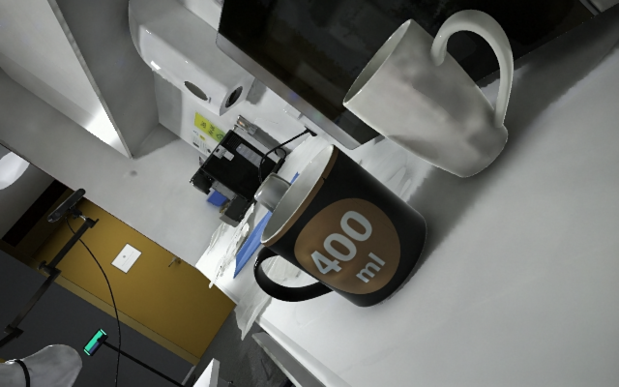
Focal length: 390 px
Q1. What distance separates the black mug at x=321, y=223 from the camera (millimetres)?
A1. 249 millimetres.

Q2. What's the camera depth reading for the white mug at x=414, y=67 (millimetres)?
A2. 236 millimetres.

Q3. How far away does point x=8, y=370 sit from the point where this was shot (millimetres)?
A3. 791 millimetres.

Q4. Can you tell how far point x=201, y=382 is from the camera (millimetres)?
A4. 1167 millimetres.

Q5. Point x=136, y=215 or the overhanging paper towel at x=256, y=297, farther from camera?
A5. Point x=136, y=215.

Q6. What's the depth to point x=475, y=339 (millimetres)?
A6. 184 millimetres.

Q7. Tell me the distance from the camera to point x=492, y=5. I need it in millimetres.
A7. 263 millimetres.

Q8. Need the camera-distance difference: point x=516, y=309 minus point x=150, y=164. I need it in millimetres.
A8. -2103 millimetres.

